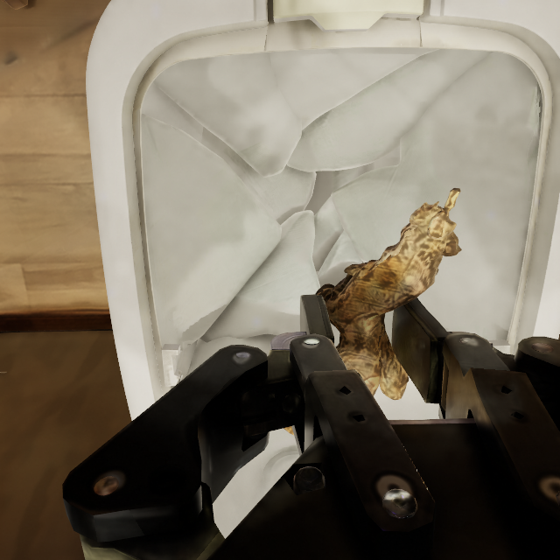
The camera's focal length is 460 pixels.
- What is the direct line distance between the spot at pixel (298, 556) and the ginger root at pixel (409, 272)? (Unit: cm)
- 9.9 centimeters
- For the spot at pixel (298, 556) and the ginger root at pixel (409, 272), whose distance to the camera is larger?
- the ginger root at pixel (409, 272)
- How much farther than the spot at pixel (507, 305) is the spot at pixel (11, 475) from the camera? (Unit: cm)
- 15.7 centimeters
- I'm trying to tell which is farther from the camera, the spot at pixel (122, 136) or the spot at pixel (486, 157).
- the spot at pixel (486, 157)
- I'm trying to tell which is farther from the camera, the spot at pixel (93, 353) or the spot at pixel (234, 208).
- the spot at pixel (93, 353)
